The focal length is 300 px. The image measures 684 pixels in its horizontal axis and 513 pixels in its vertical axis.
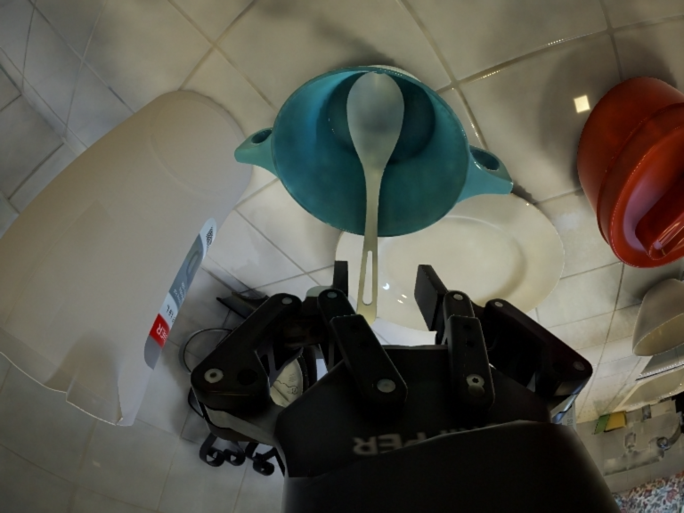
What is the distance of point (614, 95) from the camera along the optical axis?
10.7 cm

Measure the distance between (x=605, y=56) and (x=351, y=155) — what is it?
186 millimetres

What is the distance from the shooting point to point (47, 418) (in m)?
0.165

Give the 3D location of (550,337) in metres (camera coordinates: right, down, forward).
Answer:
(0.083, 0.032, 0.094)

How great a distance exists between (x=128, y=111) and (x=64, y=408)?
310 millimetres

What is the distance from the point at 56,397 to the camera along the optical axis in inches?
7.18

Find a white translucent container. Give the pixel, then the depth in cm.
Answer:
(118, 215), 11.4 cm

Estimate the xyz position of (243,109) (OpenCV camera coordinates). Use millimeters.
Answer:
(-71, -107, 189)

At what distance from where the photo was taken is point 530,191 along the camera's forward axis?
0.189m

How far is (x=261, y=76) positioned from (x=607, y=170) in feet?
0.723

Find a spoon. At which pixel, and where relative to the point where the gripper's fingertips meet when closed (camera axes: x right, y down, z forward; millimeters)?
(381, 117), offset (1, -94, -11)

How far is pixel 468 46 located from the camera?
0.127m

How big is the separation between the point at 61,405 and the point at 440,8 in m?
0.459

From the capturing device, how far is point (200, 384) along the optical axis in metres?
0.071

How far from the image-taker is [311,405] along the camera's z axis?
7.2 centimetres

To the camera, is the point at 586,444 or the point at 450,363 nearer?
the point at 450,363

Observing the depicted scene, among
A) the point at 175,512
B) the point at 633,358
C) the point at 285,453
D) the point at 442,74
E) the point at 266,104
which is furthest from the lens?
the point at 633,358

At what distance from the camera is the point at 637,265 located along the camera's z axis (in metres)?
0.135

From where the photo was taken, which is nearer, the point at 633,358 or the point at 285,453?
the point at 285,453
